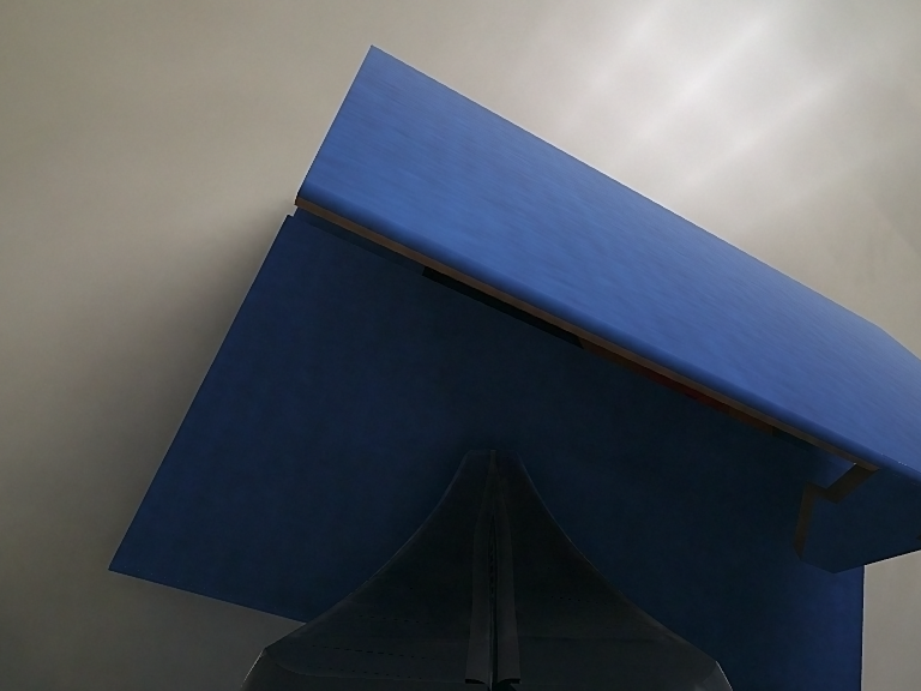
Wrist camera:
Q: Determine the lateral and vertical displacement of the end effector required to align it with point (625,202) in the gripper's frame.
a) 3 cm to the left, then 5 cm up
b) 3 cm to the right, then 5 cm down
c) 3 cm to the left, then 5 cm down
d) 3 cm to the right, then 5 cm up
A: d
Q: How far in the gripper's pointing direction does point (360,59) lie beyond the fingertips?
a) 21 cm
b) 9 cm
c) 14 cm
A: c
Q: Relative to my fingertips, how far to the side is point (360,59)?
a) 5 cm to the left
b) 5 cm to the right
A: a
Q: wrist camera vertical offset from the tool axis to point (780,211)
a) 3 cm down
b) 3 cm up
A: b
Q: Point (780,211): left or right of the hand?
a) right
b) left
A: a
Q: What is the remaining forward travel for the fingers to reach point (780,211)?
a) 33 cm
b) 19 cm
A: b
Q: If the end effector travels 6 cm straight along where it's pointed, does it stop short of point (625,202)?
a) Yes
b) No
A: b
